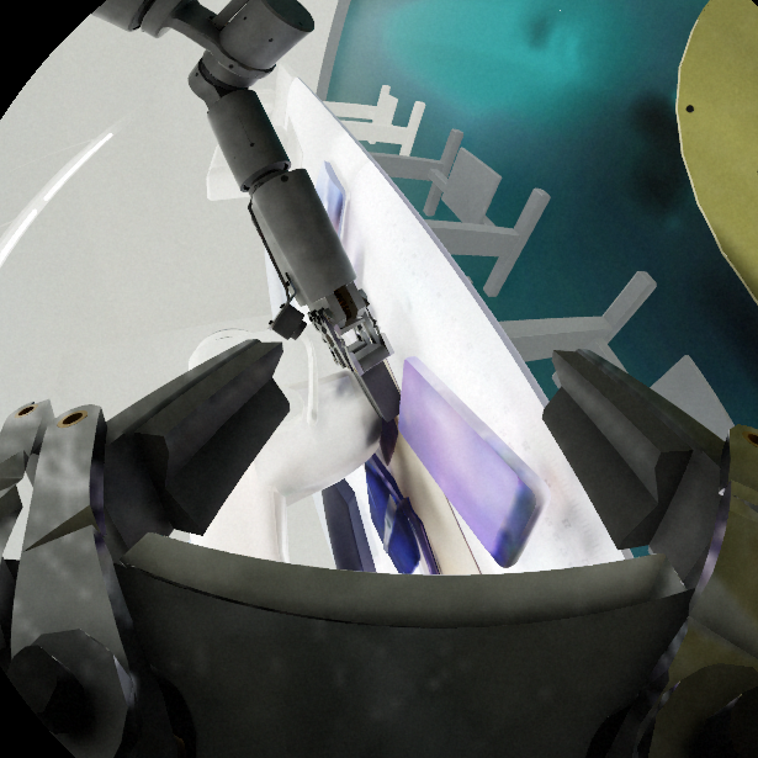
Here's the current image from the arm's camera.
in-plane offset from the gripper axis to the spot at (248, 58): Left 5.1 in / up 8.1 in
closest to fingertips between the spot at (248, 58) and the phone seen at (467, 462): The phone seen at (467, 462)
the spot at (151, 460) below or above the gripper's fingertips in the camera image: Below
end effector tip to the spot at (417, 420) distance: 6.7 in
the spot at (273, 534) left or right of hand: Left
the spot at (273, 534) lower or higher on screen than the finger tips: Lower
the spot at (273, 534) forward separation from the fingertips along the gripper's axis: 3.5 in
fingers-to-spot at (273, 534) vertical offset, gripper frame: Down 7.0 in
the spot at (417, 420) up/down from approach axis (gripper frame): Down 3.7 in
